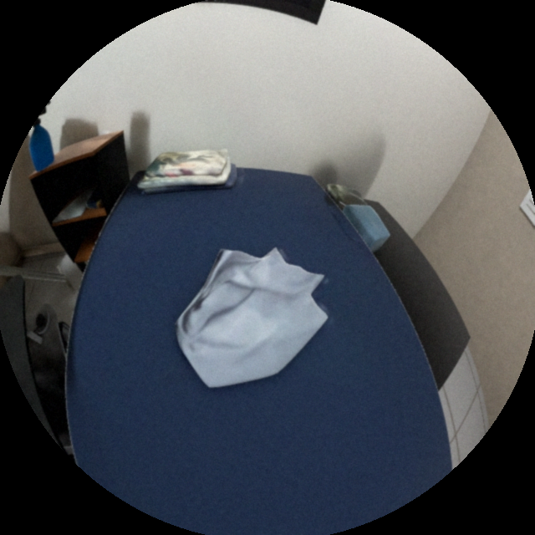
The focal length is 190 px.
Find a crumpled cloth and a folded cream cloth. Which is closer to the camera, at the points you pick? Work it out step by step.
Crumpled cloth: at (244, 333), depth ~ 24.3 cm
Folded cream cloth: at (216, 179), depth ~ 47.8 cm
Compare the depths: 24.3 < 47.8
Answer: crumpled cloth
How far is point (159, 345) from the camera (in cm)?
23.3
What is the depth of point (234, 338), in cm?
23.5
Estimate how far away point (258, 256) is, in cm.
38.6
